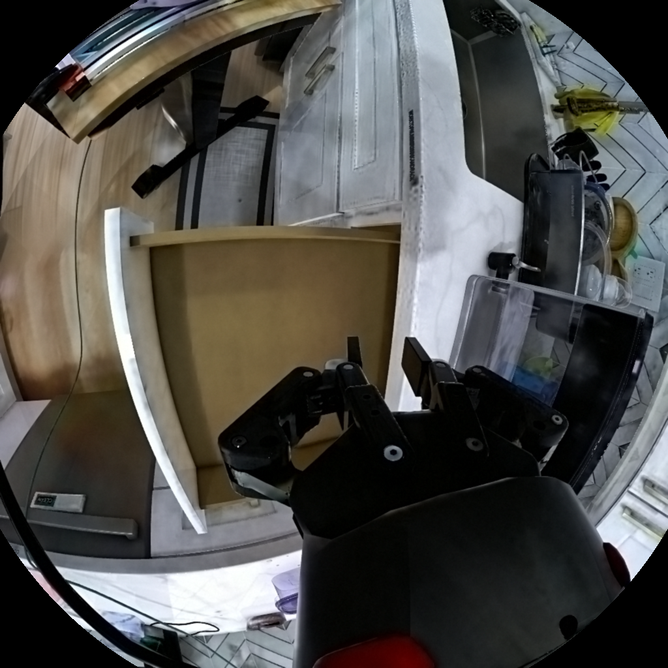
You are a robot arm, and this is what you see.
Looking through the camera, the surface at column 348, row 101 is about 14.9 inches away.
The distance from the camera to the dish rack near column 544, row 186 is 14.9 inches.
Of the surface at column 539, row 202 and the surface at column 448, row 57, the shallower in depth is the surface at column 448, row 57.
The camera is separated from the surface at column 355, row 516 by 2.1 inches.
Seen from the camera, the surface at column 291, row 136 lies at a depth of 27.1 inches.
Of the two, the surface at column 357, row 168 and the surface at column 208, row 213, the one nearest the camera is the surface at column 357, row 168.
As the crow flies, the surface at column 357, row 168 to the dish rack near column 544, row 186 is 16.0 inches.
